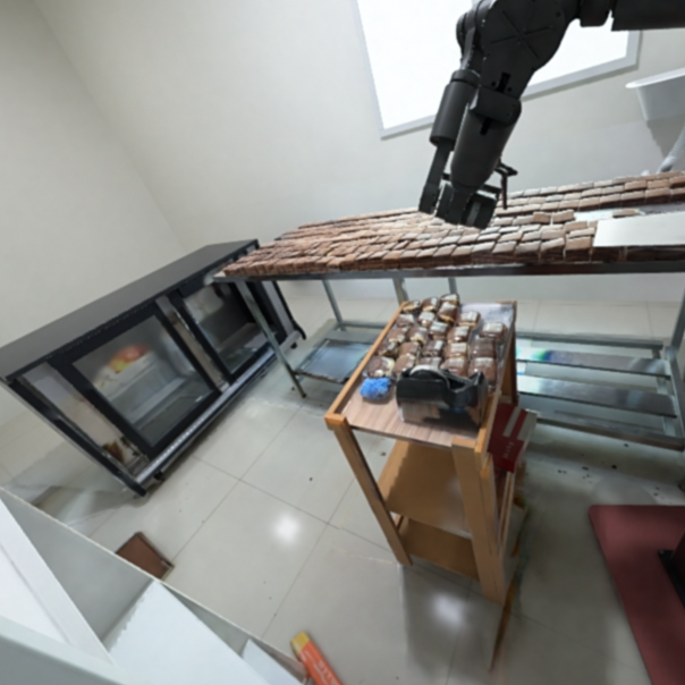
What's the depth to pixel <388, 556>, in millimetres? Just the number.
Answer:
1165
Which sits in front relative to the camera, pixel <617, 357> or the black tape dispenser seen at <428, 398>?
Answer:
black tape dispenser seen at <428, 398>
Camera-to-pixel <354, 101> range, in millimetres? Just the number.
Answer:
1995
